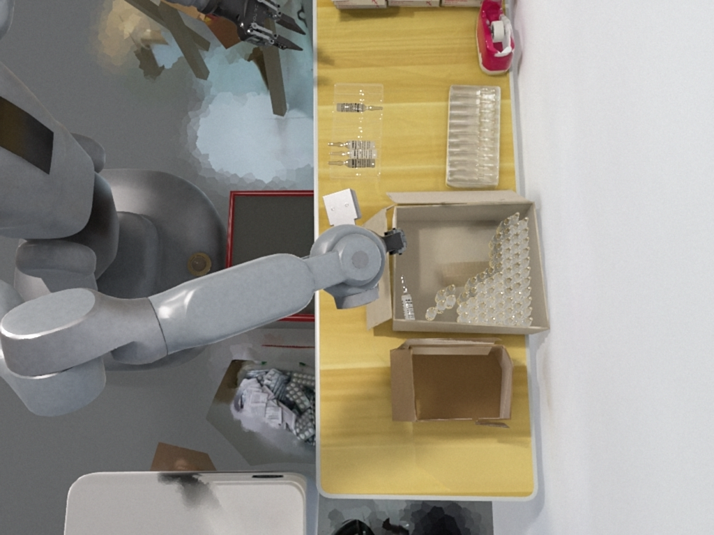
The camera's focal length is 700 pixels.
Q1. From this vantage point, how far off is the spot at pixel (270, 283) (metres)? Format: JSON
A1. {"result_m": 0.81}

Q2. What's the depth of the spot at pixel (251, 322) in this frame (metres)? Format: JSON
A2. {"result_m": 0.80}

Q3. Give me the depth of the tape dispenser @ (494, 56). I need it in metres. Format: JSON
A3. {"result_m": 1.37}

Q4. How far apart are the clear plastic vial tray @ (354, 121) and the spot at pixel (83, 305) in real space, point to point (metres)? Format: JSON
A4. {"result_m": 0.80}

